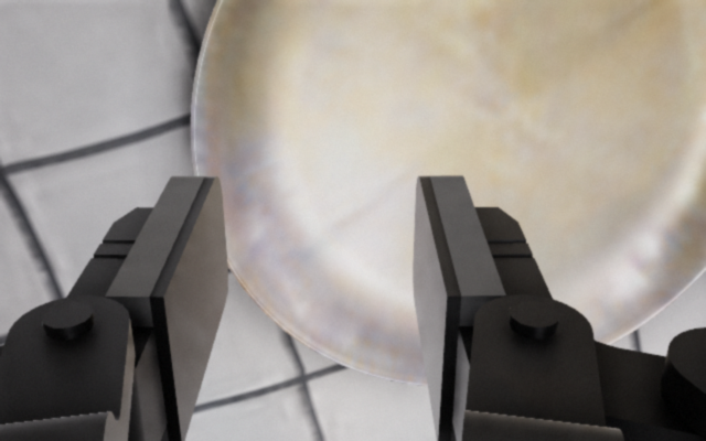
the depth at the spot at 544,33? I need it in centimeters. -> 18.1 cm.
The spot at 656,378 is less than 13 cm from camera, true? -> Yep.
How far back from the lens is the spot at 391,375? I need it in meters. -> 0.205 m.
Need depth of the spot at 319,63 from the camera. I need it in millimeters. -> 174 mm.
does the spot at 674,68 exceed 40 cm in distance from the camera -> Nope.
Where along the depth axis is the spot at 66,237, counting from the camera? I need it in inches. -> 7.2 in.
